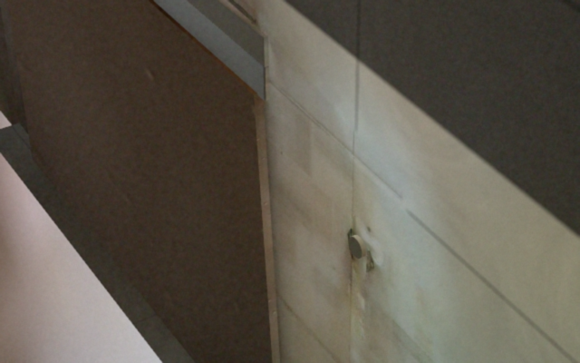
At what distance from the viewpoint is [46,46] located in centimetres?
200.0

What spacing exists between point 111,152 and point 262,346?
429 mm

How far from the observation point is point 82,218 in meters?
2.135

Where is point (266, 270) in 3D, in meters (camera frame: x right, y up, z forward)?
(-0.027, -0.105, 1.538)

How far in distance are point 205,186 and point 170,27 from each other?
0.670 feet

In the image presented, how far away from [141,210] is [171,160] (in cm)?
19.4

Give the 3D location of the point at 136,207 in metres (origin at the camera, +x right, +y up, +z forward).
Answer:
(-0.221, -0.037, 1.878)

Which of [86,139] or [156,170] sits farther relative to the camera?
[86,139]

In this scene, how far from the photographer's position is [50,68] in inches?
79.54

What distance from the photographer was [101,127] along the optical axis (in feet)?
6.228

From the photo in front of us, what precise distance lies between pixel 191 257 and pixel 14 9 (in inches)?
23.25

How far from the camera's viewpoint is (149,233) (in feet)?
6.124

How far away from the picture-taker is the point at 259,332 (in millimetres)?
1620

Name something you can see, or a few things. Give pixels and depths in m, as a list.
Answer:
- wall tap (356, 240): 1.315 m

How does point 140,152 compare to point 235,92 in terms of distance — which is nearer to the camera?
point 235,92

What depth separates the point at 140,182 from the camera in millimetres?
1825

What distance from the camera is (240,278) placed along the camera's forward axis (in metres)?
1.615
